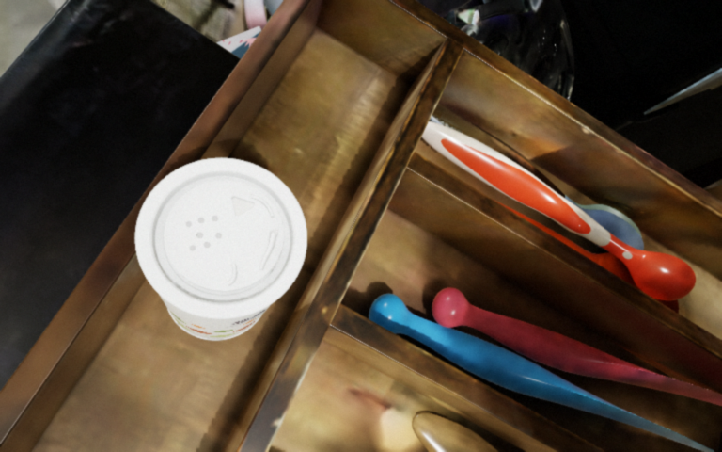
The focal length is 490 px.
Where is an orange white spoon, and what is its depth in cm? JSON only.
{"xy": [668, 282], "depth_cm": 24.8}
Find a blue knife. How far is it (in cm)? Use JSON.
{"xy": [439, 339], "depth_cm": 21.5}
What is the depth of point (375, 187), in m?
0.193
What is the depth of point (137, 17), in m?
0.223
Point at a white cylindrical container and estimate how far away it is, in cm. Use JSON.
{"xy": [215, 259], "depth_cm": 12.5}
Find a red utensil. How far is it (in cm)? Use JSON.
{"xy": [584, 363], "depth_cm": 23.4}
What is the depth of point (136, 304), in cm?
19.6
